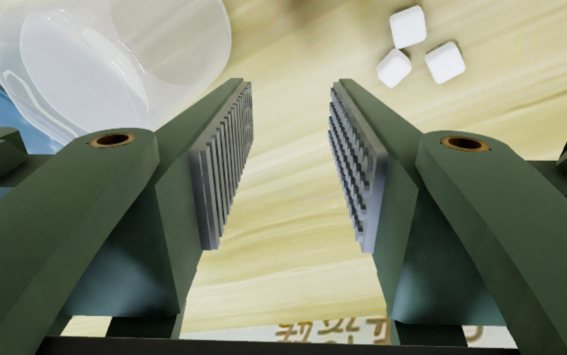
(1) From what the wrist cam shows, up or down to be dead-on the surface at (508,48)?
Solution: up
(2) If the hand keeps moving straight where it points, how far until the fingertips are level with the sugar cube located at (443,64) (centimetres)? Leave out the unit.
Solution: 7.1
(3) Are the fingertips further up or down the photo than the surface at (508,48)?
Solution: down
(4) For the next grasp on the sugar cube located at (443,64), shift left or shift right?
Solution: right
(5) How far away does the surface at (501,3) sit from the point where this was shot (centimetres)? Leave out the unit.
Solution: 16.3
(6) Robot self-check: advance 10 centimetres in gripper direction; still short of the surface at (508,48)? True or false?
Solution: false
